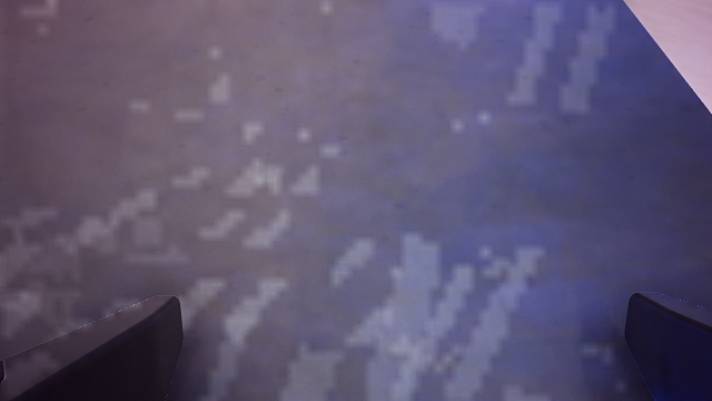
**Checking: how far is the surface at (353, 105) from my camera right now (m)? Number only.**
0.172

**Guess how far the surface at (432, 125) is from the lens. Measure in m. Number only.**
0.165

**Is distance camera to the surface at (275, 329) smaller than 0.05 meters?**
No

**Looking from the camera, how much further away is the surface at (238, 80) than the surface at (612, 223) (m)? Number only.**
0.046

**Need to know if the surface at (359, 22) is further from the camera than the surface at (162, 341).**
Yes

